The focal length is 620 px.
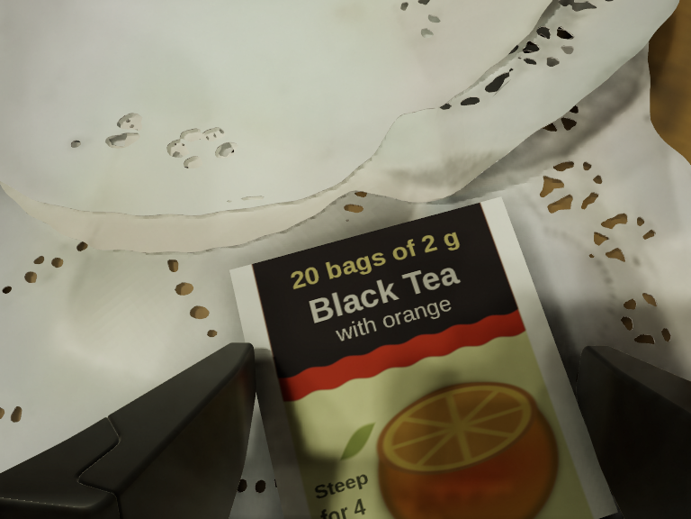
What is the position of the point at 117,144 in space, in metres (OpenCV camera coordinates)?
(-0.052, -0.026, 0.140)

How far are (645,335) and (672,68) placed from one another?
0.064 m

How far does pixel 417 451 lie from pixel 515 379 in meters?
0.022

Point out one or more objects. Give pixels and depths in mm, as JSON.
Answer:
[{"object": "doily", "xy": [450, 148], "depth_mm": 129}]

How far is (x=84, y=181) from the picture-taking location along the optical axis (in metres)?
0.134

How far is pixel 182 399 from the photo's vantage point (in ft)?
0.271

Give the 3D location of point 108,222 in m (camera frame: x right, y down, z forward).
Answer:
(-0.051, -0.008, 0.133)

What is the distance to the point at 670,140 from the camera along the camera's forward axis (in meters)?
0.138

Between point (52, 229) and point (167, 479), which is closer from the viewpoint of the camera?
point (167, 479)

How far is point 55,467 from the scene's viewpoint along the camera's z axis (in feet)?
0.212

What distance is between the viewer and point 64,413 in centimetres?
12.2

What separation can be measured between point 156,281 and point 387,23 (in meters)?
0.077

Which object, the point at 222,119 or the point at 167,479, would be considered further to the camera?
the point at 222,119

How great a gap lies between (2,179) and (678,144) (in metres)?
0.148

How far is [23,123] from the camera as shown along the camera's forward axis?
0.138 meters

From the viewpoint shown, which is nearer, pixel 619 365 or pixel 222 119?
pixel 619 365

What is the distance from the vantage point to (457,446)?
0.354ft

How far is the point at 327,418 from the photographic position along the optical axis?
11.0 centimetres
